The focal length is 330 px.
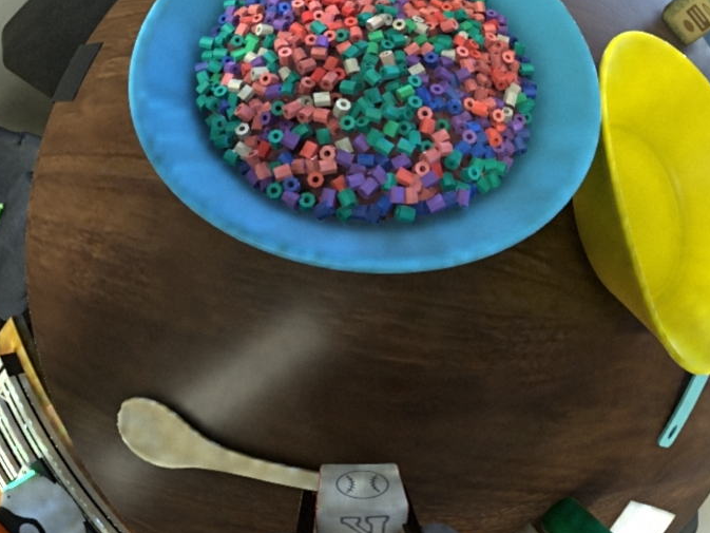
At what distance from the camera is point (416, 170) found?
0.11 meters

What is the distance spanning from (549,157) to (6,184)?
1.32 m

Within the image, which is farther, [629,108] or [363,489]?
[629,108]

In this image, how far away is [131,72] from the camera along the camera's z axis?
0.09m

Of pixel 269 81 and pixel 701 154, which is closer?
pixel 269 81

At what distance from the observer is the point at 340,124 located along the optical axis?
10.6cm

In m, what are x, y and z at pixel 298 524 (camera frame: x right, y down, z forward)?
(-0.018, 0.083, 0.085)

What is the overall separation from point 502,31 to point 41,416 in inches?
27.71

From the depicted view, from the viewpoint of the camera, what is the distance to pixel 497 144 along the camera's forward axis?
11.1cm

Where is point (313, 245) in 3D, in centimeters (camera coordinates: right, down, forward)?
(-1.1, -0.6, 9.0)

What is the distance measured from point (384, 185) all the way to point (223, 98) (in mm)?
70

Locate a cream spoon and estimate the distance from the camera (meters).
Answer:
(144, 437), 0.138 meters

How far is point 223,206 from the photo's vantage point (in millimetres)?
90

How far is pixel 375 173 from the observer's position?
107 millimetres

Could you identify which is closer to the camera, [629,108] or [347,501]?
[347,501]

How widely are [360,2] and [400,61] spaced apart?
36 mm

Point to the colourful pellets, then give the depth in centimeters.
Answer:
(376, 53), 11.1 centimeters

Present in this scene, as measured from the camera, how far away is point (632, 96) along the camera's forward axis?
0.14 m

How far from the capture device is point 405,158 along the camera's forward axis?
10.7 cm
